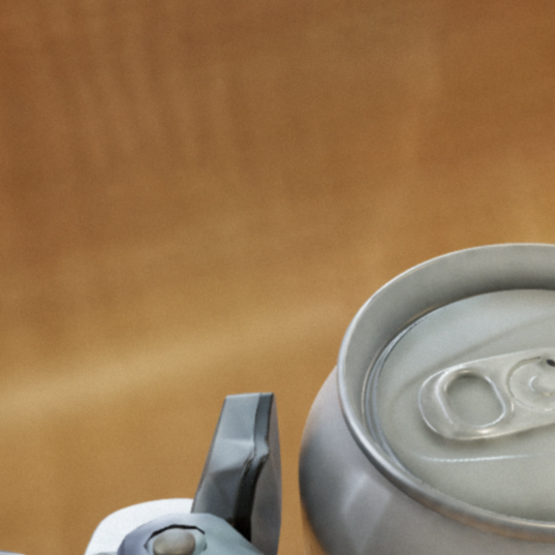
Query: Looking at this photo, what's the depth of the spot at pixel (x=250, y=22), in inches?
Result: Estimated at 11.2 in.
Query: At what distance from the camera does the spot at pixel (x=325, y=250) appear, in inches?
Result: About 12.0 in from the camera.
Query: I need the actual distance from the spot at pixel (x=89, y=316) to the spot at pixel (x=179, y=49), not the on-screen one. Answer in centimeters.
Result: roughly 7.4 cm
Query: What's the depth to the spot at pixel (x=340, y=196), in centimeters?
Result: The depth is 30.6 cm.
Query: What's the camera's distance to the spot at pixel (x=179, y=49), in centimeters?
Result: Somewhere near 28.2 cm.
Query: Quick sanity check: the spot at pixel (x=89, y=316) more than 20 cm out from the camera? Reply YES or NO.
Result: YES
